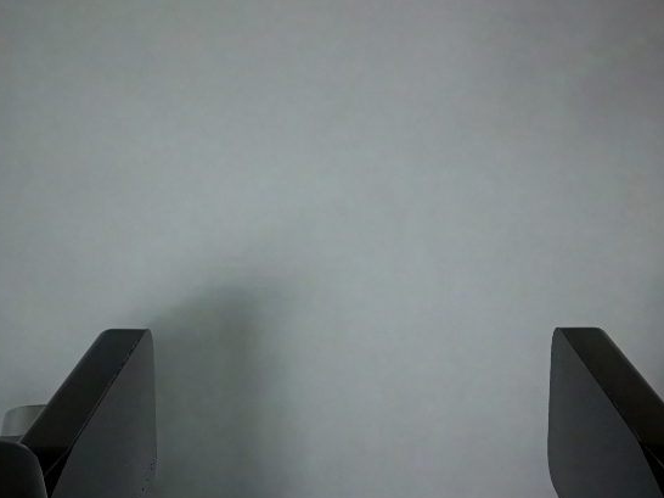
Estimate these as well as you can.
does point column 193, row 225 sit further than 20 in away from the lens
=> No
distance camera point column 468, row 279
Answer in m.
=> 0.230 m, roughly.
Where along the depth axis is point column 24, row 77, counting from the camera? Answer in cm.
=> About 22.0 cm from the camera.
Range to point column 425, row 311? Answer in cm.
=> 22.4 cm.
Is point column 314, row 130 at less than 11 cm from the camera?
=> No
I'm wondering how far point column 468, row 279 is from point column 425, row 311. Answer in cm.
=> approx 1.5 cm
